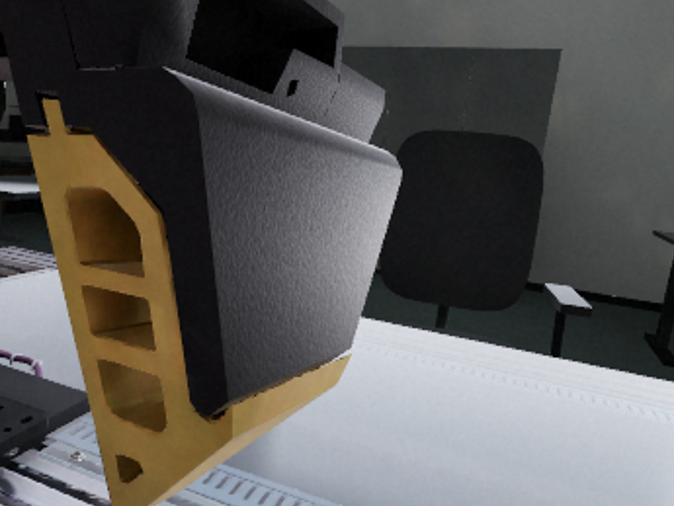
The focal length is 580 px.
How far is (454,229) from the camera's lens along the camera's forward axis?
6.387 ft

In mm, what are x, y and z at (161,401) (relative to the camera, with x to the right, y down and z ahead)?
(-26, 22, 84)

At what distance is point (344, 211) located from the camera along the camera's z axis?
3.33 inches

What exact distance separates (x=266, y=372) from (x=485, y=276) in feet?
6.297

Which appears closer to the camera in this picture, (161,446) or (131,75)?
(131,75)

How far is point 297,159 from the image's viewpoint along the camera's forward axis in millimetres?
69

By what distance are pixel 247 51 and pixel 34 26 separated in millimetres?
30

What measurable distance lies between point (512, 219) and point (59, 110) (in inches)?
76.76

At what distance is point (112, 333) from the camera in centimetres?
7.3

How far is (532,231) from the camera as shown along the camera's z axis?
1.915 metres

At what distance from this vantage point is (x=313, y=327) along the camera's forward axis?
0.268 ft

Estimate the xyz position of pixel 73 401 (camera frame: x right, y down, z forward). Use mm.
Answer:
(-217, 123, 453)

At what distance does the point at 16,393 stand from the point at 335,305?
462 mm

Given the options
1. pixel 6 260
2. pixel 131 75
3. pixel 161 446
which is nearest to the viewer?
pixel 131 75

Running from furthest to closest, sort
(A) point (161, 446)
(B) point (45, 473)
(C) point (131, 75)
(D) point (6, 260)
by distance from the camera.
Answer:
1. (D) point (6, 260)
2. (B) point (45, 473)
3. (A) point (161, 446)
4. (C) point (131, 75)

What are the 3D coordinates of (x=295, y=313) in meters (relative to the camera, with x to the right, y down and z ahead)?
(-0.006, 0.008, 0.076)

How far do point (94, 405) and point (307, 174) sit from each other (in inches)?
1.70

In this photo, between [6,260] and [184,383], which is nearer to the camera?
[184,383]

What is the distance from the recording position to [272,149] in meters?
0.063

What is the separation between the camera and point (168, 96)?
0.168 ft

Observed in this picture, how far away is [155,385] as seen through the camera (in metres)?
0.084

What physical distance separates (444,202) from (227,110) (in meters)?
1.933

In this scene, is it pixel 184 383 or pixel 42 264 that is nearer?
pixel 184 383
